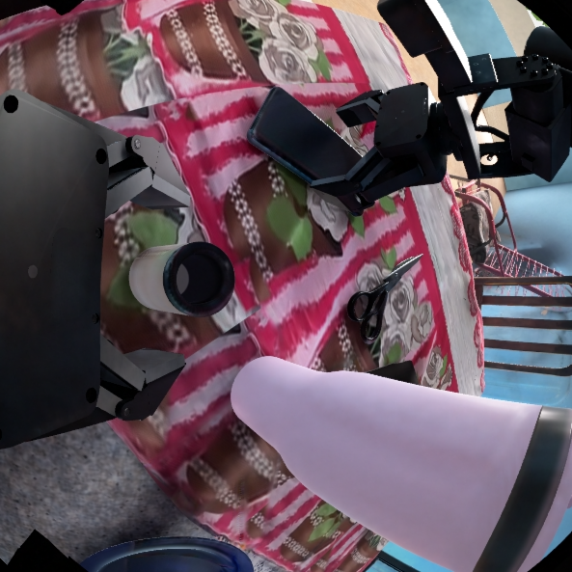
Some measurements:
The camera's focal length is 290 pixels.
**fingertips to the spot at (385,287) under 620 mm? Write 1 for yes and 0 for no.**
1

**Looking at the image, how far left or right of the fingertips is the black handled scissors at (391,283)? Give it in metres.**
0.163 m right to line up with the black handled scissors at (391,283).

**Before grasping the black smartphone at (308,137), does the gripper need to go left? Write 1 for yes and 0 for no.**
0

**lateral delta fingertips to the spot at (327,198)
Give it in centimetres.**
I'd say 8.4 cm right.

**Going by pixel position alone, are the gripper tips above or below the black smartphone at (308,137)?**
The gripper tips appear below the black smartphone at (308,137) in the picture.

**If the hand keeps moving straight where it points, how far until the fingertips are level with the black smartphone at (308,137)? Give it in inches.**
The black smartphone at (308,137) is 4.8 in ahead.

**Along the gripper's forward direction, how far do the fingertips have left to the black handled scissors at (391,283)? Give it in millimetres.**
Estimated 231 mm.

